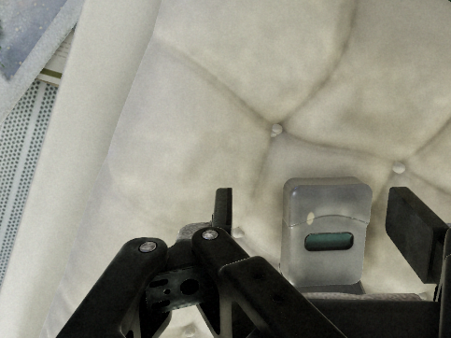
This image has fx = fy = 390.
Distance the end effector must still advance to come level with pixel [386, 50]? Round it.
0.02 meters
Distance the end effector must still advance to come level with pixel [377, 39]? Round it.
0.02 meters
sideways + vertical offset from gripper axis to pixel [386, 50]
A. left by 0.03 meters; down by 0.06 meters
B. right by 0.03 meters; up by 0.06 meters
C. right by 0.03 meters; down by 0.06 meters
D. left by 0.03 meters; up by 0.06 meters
B. right by 0.03 meters; up by 0.06 meters
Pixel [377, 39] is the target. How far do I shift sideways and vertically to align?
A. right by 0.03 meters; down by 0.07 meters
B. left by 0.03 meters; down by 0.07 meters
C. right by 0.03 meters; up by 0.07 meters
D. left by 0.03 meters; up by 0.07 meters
C. right by 0.03 meters; up by 0.07 meters
